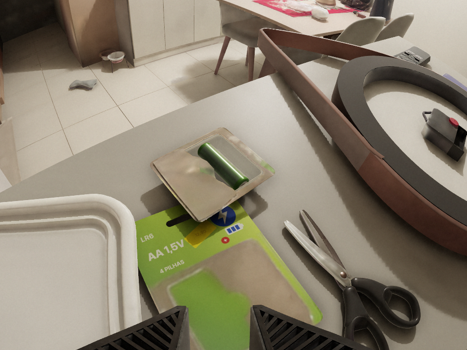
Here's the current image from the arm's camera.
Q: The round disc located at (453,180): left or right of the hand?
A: right
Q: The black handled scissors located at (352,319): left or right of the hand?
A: right
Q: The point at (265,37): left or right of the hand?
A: right
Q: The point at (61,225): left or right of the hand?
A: left
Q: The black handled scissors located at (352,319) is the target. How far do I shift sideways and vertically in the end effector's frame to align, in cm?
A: 8.4 cm right and 3.9 cm down
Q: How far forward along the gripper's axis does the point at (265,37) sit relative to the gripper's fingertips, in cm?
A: 28.6 cm
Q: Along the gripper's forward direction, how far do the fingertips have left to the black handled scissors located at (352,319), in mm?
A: 76 mm
